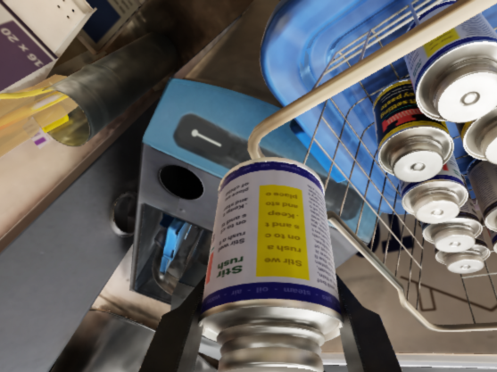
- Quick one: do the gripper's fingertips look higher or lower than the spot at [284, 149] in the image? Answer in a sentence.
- The gripper's fingertips are lower in the image.
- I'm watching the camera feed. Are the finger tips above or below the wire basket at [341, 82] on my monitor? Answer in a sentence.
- The finger tips appear below the wire basket at [341, 82] in the camera image.
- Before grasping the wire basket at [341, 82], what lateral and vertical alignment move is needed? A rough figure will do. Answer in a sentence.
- Move 4 centimeters right and 9 centimeters up.
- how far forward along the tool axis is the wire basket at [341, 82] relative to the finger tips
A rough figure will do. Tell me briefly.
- 5 centimeters ahead.
